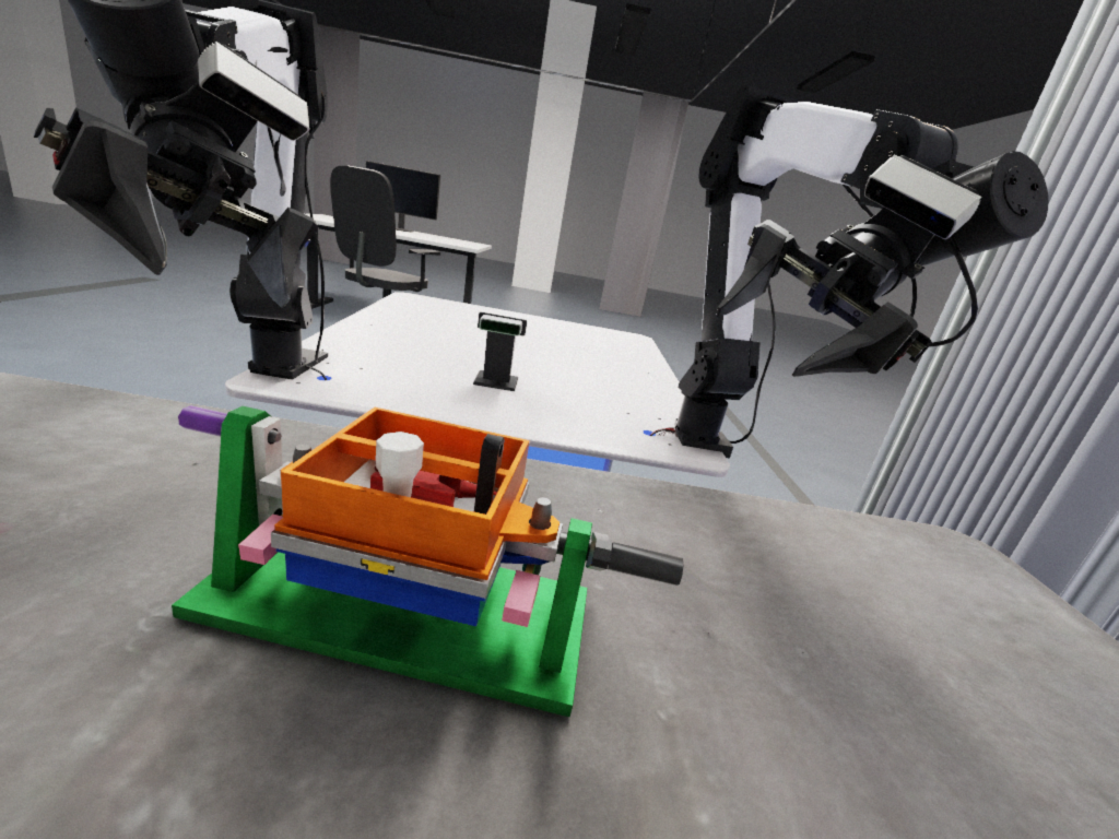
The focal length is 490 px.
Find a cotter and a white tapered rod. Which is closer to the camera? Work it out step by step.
Cotter: at (518, 591), depth ≈ 28.2 cm
White tapered rod: at (404, 462), depth ≈ 25.4 cm
Depths: 25.4 < 28.2
Answer: white tapered rod
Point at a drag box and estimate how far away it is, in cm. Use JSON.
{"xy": [387, 590], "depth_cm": 27.7}
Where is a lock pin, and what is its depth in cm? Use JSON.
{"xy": [200, 414], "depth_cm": 31.0}
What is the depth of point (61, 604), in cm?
30.3
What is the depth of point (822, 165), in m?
0.495
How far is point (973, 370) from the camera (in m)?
1.422
